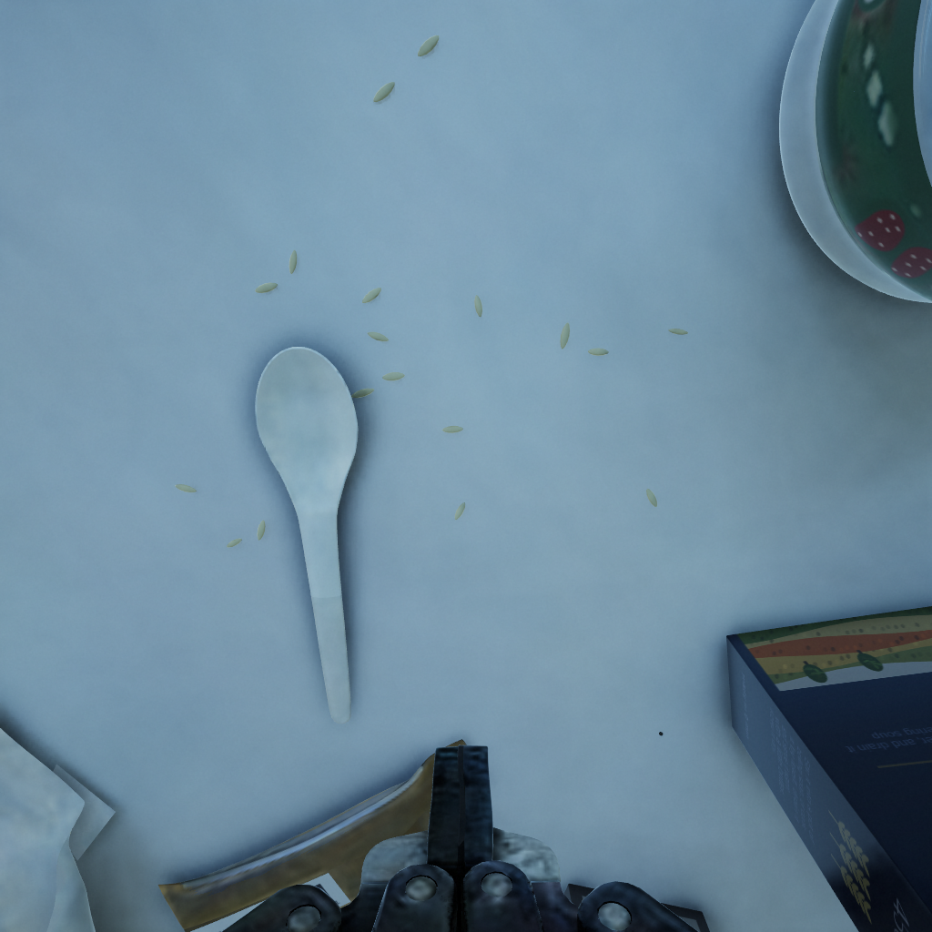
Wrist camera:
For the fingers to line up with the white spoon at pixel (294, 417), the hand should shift 58mm to the left.
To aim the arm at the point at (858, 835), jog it 105mm to the right and 30mm down.
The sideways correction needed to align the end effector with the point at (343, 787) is 49mm to the left.
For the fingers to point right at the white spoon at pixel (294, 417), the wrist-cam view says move up.
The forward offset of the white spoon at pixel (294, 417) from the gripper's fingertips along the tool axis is 97mm.
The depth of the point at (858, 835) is 183mm.
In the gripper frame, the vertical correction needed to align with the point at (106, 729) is 57mm down.
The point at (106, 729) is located 187mm from the end effector's fingertips.
